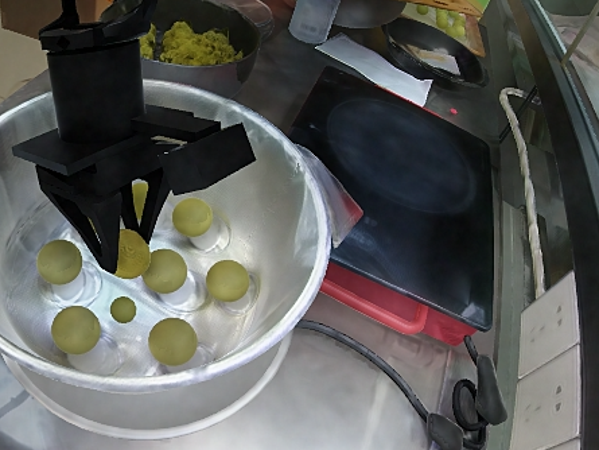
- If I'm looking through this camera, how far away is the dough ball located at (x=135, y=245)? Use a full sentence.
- The camera is separated from the dough ball located at (x=135, y=245) by 0.312m.
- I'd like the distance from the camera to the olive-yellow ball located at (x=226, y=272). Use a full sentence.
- From where the picture was taken, the olive-yellow ball located at (x=226, y=272) is about 0.338m away.
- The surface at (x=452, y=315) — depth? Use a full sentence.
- The scene depth at the surface at (x=452, y=315) is 0.426m.
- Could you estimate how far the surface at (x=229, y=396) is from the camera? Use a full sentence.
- The surface at (x=229, y=396) has a depth from the camera of 0.347m.
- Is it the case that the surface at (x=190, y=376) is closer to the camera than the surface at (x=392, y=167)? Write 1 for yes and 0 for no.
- 1
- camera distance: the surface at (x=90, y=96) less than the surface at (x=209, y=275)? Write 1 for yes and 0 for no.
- 1
